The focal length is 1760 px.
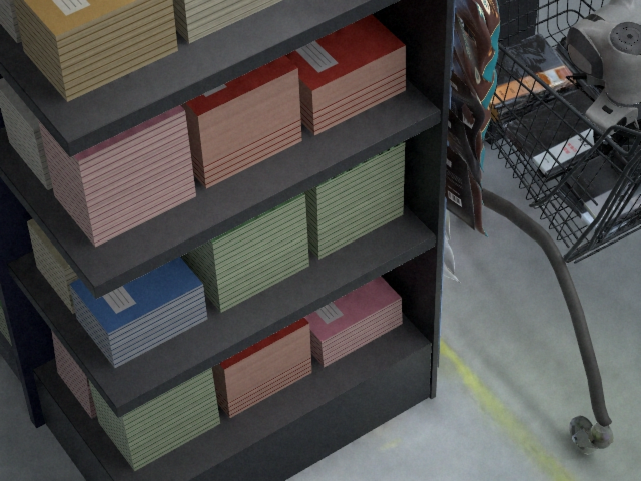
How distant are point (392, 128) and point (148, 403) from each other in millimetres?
682

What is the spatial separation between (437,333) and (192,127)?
861 mm

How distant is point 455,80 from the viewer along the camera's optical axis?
2971mm

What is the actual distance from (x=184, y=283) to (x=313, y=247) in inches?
10.91

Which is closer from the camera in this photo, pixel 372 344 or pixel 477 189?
pixel 477 189

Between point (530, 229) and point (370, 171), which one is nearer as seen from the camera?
point (370, 171)

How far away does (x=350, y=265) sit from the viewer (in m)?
3.199

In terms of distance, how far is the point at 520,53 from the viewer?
354.0cm

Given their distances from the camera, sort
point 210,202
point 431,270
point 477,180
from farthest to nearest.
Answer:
point 431,270, point 477,180, point 210,202

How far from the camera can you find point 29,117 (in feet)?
9.227

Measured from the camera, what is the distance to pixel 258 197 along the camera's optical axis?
287.7cm

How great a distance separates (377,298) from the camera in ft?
11.323

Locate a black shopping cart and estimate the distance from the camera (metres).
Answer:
(592, 440), 3.416 metres

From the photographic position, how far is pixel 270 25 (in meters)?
2.677

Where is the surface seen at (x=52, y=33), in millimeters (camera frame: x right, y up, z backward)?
(-379, 292, -2484)

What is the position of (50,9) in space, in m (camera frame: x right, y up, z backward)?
(-0.386, 0.330, -2.515)

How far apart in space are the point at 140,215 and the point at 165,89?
0.310 m

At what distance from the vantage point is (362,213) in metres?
3.197
